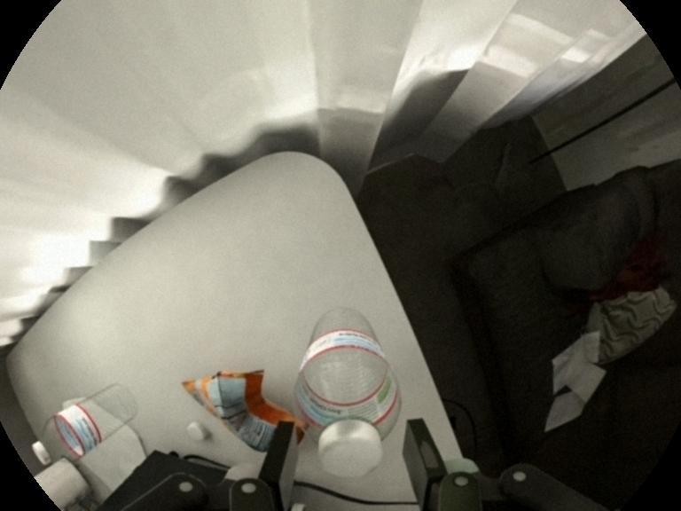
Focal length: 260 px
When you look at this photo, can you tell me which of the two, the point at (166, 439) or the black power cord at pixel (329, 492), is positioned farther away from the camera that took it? My answer is the point at (166, 439).
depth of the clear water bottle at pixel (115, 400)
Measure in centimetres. It's roughly 23.1 centimeters from the lens.
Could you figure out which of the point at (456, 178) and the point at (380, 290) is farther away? The point at (456, 178) is more distant.
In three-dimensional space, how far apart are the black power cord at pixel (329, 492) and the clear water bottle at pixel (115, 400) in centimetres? About 31.8 centimeters, straight-line.
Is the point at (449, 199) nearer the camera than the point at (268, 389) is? No
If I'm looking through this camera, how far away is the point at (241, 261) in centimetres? I'd say 28.0 centimeters.
